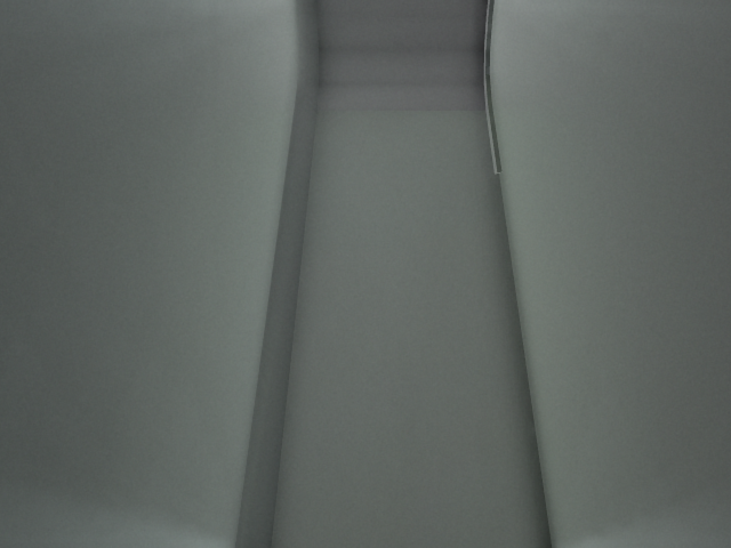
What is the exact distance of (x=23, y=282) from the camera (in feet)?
0.284

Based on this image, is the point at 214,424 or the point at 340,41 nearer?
the point at 214,424

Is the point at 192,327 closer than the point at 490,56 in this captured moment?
Yes

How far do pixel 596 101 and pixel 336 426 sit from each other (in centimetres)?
12.5

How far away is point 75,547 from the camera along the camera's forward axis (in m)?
0.101

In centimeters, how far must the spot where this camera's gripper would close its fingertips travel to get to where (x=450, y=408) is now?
15.2

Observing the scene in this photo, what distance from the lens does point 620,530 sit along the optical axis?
14.8 centimetres

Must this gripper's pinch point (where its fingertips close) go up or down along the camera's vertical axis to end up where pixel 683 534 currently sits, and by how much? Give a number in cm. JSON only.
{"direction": "down", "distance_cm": 2.7}

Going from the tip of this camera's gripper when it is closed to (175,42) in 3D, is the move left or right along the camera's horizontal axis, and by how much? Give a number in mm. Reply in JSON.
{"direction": "left", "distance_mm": 40}

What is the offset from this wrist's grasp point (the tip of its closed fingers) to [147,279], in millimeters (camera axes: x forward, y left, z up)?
(35, 41, 12)

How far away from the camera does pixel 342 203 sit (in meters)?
0.301

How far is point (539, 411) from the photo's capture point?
0.756 feet

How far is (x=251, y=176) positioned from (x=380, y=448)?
9.0 cm

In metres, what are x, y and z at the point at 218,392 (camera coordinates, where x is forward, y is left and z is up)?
(0.182, 0.035, -0.028)

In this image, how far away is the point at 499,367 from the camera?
0.829ft

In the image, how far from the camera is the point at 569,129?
0.628 ft

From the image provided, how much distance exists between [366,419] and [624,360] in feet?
0.354

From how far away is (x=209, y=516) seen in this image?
0.173 m

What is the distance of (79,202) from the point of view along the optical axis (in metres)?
0.102

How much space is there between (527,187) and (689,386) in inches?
5.72

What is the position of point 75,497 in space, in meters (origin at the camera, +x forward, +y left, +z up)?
(0.101, 0.037, -0.029)

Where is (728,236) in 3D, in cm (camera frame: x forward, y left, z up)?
(10.0, -4.8, 0.5)

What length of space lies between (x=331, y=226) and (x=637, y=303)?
0.169 m

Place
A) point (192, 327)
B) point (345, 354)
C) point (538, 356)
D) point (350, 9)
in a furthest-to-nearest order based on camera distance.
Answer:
point (350, 9), point (345, 354), point (538, 356), point (192, 327)

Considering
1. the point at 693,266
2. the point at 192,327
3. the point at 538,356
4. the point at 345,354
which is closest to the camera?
the point at 693,266

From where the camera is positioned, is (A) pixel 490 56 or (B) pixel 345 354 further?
(A) pixel 490 56

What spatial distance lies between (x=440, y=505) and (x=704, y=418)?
0.406ft
